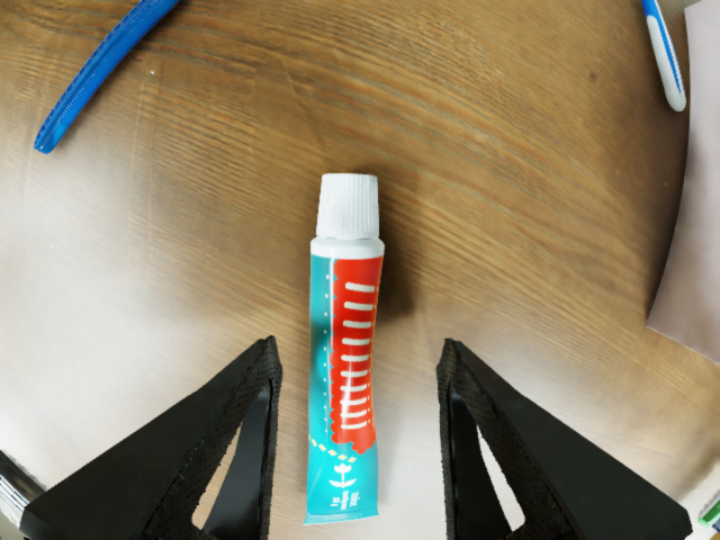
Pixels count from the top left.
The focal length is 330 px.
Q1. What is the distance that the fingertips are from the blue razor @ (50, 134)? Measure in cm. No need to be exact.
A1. 15 cm.

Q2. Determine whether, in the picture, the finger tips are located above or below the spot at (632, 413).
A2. Above.

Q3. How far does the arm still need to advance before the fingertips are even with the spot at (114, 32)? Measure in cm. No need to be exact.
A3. 4 cm.

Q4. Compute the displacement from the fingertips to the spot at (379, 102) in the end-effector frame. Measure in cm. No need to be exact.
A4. Right: 1 cm, up: 7 cm and forward: 4 cm.

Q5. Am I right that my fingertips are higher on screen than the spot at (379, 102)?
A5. No.

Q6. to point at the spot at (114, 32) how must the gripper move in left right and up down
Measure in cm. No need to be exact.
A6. Left: 9 cm and up: 11 cm.

